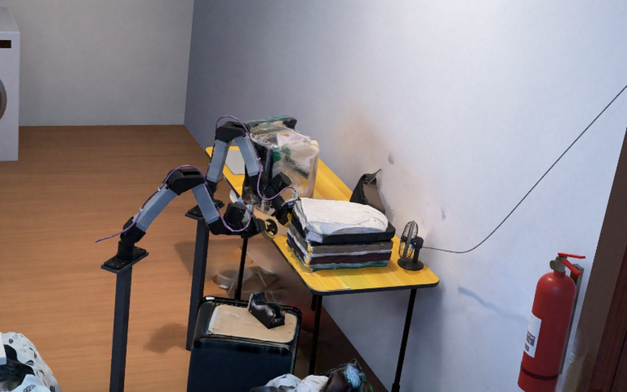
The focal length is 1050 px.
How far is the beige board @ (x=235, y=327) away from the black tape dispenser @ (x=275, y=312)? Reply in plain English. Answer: The estimated distance from the black tape dispenser @ (x=275, y=312) to the beige board @ (x=235, y=327) is 0.17 m.
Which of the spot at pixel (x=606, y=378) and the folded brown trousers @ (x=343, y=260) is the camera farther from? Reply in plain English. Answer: Seen from the camera, of the spot at pixel (x=606, y=378) and the folded brown trousers @ (x=343, y=260) the further one is the folded brown trousers @ (x=343, y=260).
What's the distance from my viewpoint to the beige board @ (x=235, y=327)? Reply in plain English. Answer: The image puts the beige board @ (x=235, y=327) at a depth of 3.96 m.
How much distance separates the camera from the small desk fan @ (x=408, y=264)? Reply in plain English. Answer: In this image, the depth of the small desk fan @ (x=408, y=264) is roughly 4.29 m.
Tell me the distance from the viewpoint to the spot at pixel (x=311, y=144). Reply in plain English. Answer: The image puts the spot at pixel (x=311, y=144) at a depth of 4.60 m.
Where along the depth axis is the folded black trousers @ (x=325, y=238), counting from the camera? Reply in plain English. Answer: From the lens, the folded black trousers @ (x=325, y=238) are about 4.09 m away.
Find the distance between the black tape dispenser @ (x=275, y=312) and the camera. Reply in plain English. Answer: From where the picture was taken, the black tape dispenser @ (x=275, y=312) is about 4.01 m away.
